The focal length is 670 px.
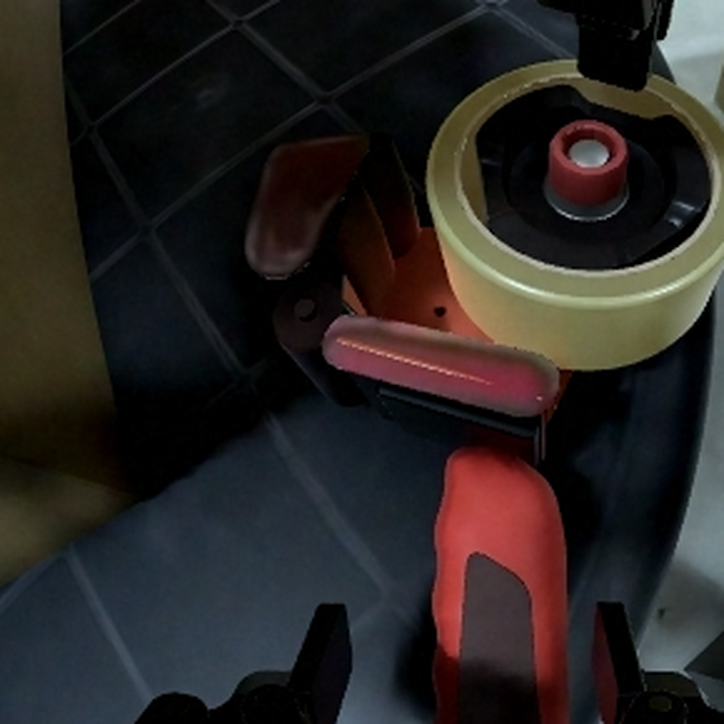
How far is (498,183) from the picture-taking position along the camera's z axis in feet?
0.648

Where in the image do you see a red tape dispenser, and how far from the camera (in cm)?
(513, 535), 16.6 cm

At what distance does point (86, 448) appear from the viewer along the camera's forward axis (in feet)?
0.738

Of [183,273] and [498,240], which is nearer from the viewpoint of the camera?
[498,240]

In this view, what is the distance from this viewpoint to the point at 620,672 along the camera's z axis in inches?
4.78

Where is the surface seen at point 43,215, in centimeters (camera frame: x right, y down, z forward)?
(-14.6, -6.8, 27.7)

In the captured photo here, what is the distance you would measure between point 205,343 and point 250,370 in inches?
1.02

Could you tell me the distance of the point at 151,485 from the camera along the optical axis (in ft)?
0.825

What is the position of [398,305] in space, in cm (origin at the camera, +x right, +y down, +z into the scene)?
(1.3, -2.1, 24.9)

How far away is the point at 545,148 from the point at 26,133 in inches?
9.63

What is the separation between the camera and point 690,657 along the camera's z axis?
2.421 ft

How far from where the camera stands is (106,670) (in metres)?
0.229

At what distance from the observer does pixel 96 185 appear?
32.7cm

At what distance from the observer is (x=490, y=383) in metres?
0.165

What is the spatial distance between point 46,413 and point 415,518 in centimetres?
13.1

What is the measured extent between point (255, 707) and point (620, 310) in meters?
0.133

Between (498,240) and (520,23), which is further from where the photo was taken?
(520,23)
